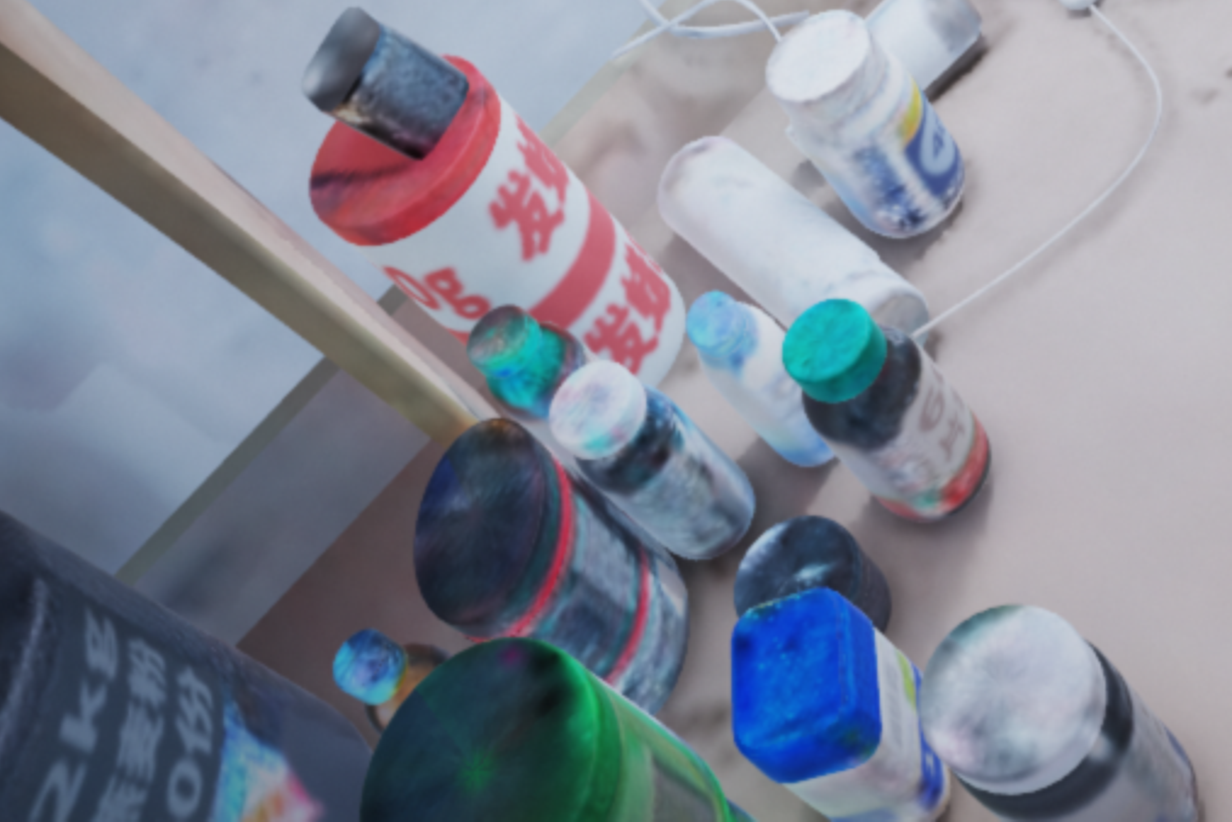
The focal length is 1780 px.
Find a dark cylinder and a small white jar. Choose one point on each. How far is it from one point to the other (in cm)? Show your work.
Dark cylinder: at (392, 66), depth ≈ 73.4 cm
Small white jar: at (910, 149), depth ≈ 80.1 cm
Difference across the image ≈ 22.2 cm
Depth difference = 80.1 - 73.4 = 6.7 cm
Straight-line distance = √(difference across the image² + depth difference²) = √(22.2² + 6.7²) = 23.2 cm
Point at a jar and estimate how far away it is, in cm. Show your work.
Location: (992, 718)
Edges: (982, 803), (1125, 681)
Size in pixels = √((1125 - 982)² + (803 - 681)²) = 188 px
Physical size ≈ 6.1 cm
Depth = focal length · physical size / size in pixels = 1780 · 6.1 / 188 = 57.8 cm
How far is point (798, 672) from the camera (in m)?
0.63
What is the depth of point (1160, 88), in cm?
80.4
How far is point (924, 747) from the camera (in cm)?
66.3
